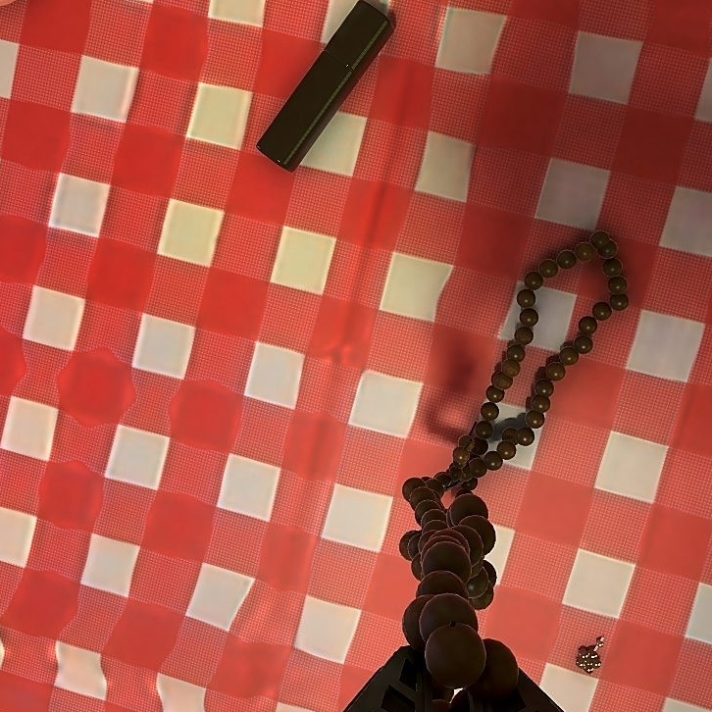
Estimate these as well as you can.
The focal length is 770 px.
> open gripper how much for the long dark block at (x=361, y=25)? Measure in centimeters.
The breadth of the long dark block at (x=361, y=25) is about 1.9 centimeters.
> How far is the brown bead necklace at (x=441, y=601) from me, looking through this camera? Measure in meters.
The brown bead necklace at (x=441, y=601) sits 0.104 meters from the camera.
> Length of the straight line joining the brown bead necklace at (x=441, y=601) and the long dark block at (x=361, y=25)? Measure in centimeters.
The distance of the brown bead necklace at (x=441, y=601) from the long dark block at (x=361, y=25) is about 25.2 centimeters.
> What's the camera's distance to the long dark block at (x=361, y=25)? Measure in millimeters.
Along the camera's viewing axis, the long dark block at (x=361, y=25) is 307 millimeters out.
